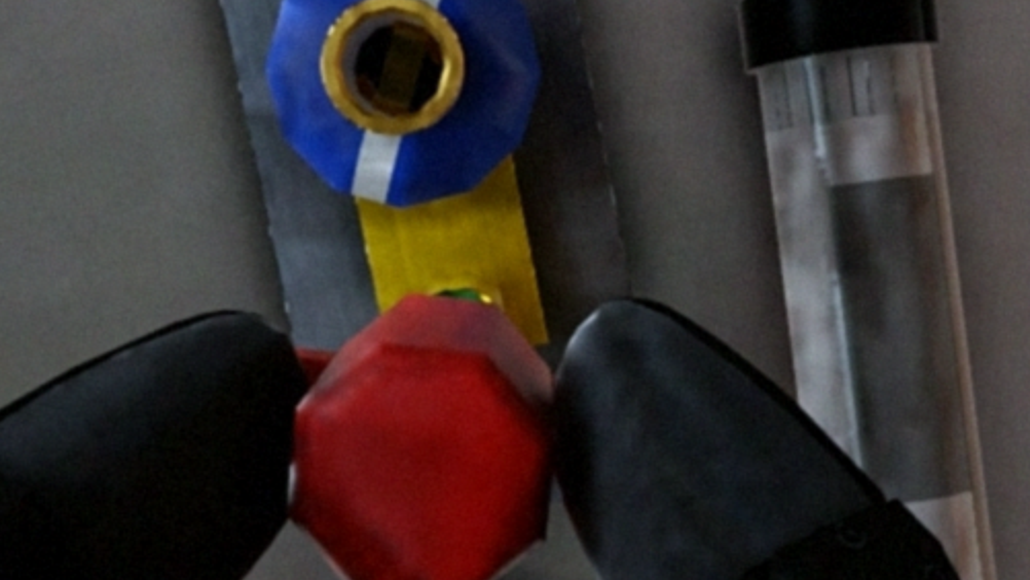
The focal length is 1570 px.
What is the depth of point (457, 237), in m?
0.32
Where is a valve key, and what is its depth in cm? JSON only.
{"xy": [428, 435], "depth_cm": 13.0}
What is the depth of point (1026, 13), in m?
0.34
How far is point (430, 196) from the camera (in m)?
0.27
